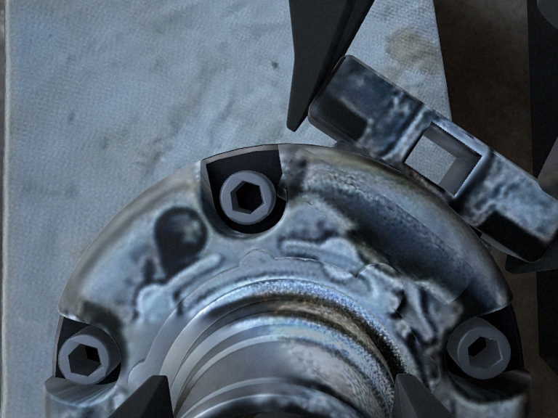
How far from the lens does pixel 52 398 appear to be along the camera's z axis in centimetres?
13.0

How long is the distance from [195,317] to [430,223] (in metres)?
0.06

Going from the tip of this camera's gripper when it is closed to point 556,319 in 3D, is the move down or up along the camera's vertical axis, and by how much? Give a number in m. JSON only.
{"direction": "down", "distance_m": 0.068}

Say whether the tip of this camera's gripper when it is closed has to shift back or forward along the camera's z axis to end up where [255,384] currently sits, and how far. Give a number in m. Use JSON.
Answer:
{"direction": "back", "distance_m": 0.020}

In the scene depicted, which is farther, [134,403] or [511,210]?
[511,210]

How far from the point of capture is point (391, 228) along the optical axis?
0.12m

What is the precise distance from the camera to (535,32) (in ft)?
1.97

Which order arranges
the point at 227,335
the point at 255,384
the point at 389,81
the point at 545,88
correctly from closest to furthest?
the point at 255,384 → the point at 227,335 → the point at 389,81 → the point at 545,88

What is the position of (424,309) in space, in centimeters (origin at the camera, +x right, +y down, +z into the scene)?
(3.3, 2.3, 12.4)

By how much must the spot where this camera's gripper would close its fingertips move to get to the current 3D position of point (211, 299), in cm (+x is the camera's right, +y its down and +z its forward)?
(-1.6, -1.6, 1.8)

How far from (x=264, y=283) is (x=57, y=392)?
5.8 centimetres

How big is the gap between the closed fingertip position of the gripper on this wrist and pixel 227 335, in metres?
0.02

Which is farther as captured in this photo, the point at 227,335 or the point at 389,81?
the point at 389,81

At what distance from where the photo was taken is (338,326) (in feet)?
0.37

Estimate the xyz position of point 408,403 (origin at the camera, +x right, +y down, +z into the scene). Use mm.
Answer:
(21, 32, 91)

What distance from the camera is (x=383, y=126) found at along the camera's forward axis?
5.80 inches

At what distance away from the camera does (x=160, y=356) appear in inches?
4.90

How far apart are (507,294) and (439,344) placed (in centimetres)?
2.0

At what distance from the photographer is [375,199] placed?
121 millimetres

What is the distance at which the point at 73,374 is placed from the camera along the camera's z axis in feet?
0.43

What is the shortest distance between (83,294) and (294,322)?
51 mm

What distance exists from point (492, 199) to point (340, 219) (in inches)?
1.99

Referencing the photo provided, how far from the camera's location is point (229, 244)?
125 mm

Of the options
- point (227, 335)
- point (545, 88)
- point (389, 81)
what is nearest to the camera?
point (227, 335)

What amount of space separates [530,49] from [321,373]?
0.61m

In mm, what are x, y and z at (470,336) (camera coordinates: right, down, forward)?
(44, 29, 127)

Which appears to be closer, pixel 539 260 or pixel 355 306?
pixel 355 306
